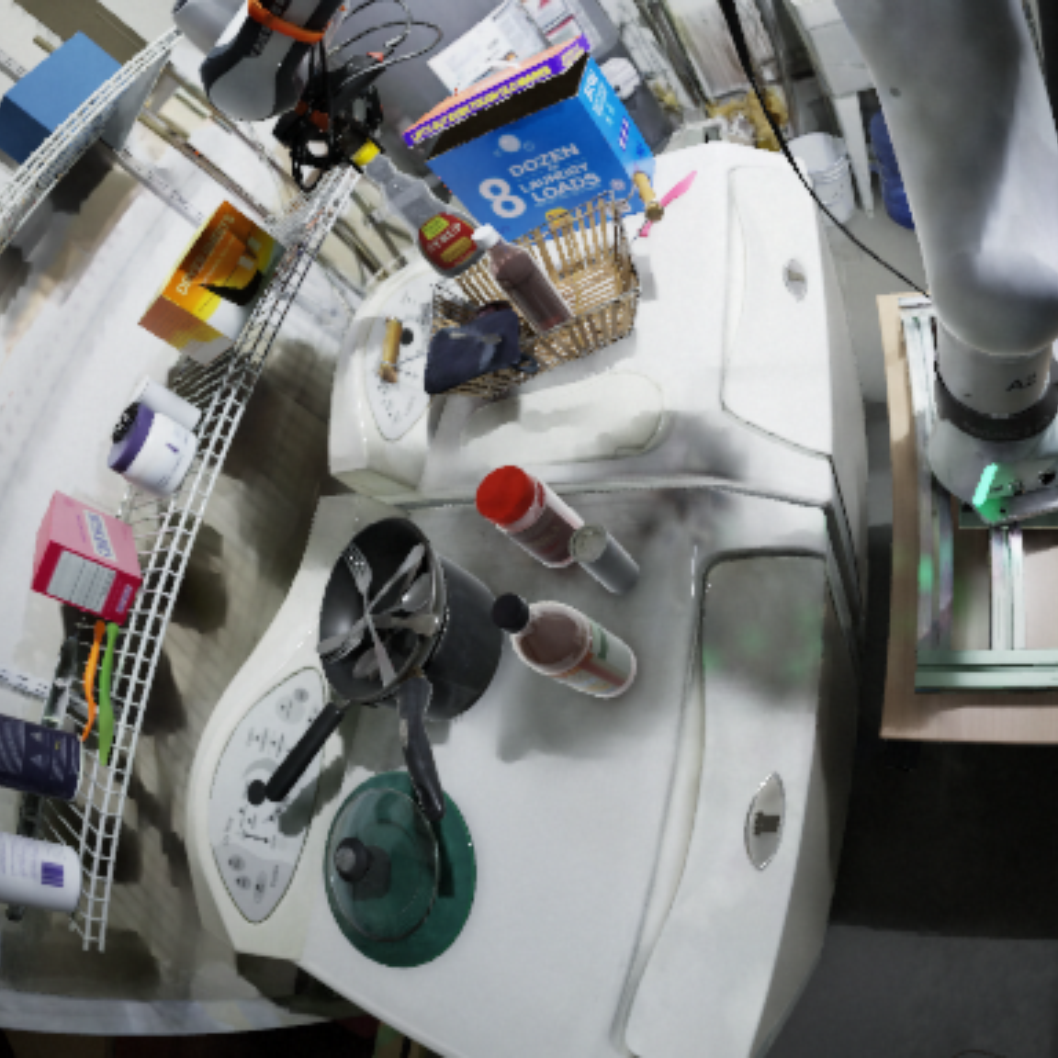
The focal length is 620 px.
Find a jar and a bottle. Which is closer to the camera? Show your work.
Jar: pixel (538, 522), depth ≈ 62.7 cm
Bottle: pixel (604, 665), depth ≈ 53.6 cm
Compare the depths: 53.6 < 62.7
Answer: bottle
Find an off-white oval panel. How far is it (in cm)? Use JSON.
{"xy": [602, 425], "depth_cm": 74.1}
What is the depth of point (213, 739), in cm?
68.6
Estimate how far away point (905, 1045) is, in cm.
78.6
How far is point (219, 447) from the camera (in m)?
1.02
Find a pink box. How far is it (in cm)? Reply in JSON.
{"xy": [92, 541], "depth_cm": 60.3}
